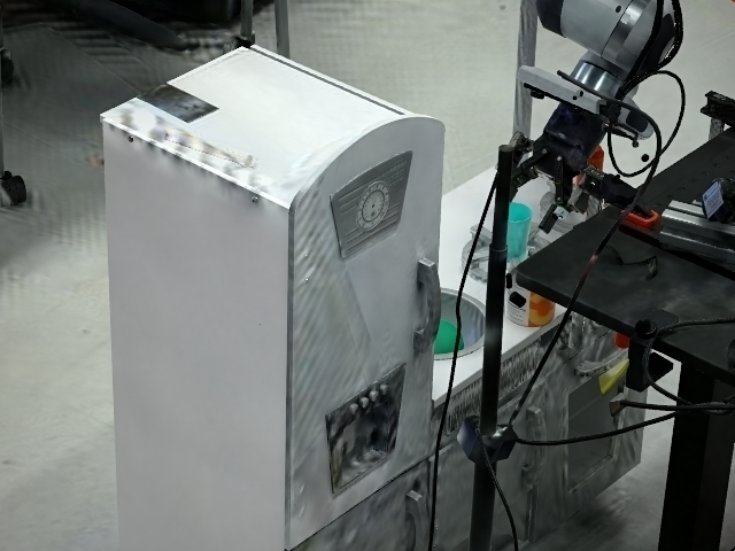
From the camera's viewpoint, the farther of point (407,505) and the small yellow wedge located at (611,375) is point (407,505).
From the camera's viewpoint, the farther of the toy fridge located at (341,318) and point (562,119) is point (562,119).
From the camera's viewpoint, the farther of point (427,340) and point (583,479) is point (583,479).
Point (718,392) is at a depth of 9.7 feet.
